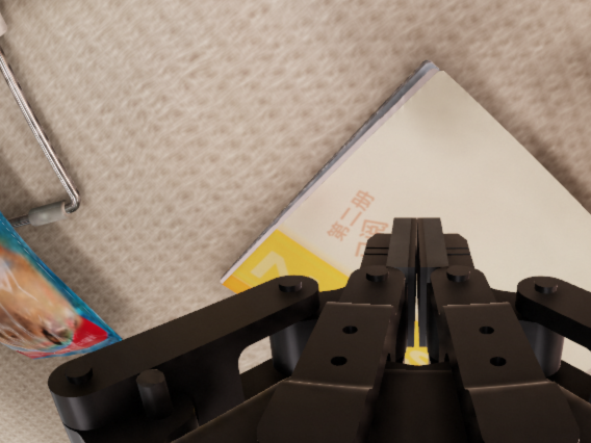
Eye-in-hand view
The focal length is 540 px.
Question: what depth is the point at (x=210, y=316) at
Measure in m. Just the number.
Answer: 0.104

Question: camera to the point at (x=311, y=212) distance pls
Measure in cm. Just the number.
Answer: 23.8

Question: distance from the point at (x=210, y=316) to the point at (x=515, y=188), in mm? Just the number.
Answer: 164

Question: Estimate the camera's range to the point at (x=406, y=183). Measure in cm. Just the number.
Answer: 22.4

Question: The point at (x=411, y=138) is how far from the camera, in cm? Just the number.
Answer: 21.1

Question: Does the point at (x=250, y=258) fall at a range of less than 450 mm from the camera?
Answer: Yep

